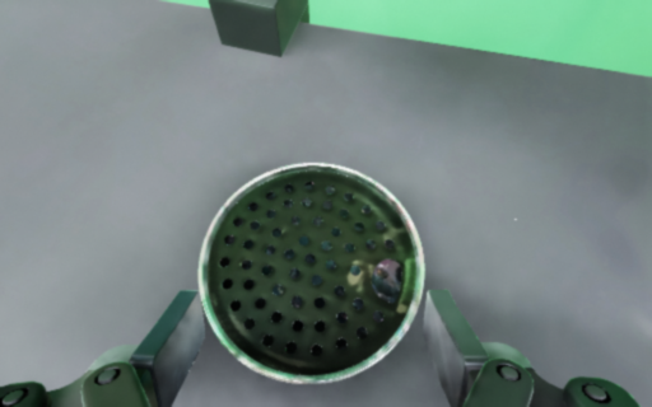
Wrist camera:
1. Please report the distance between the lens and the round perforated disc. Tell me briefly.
139 millimeters.
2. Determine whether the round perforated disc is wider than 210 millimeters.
No
